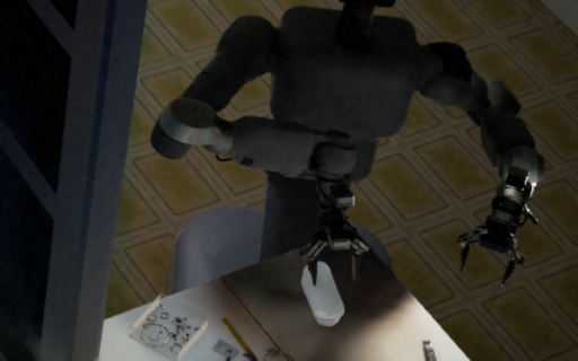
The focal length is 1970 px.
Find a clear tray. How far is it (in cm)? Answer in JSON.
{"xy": [183, 313], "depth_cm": 422.5}
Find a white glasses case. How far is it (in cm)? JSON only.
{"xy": [329, 311], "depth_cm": 425.0}
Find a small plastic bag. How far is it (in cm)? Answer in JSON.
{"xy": [219, 348], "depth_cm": 418.2}
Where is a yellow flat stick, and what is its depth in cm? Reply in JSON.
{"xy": [238, 339], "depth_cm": 420.7}
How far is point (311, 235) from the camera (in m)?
4.92
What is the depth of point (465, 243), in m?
4.20
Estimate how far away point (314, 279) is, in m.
4.27
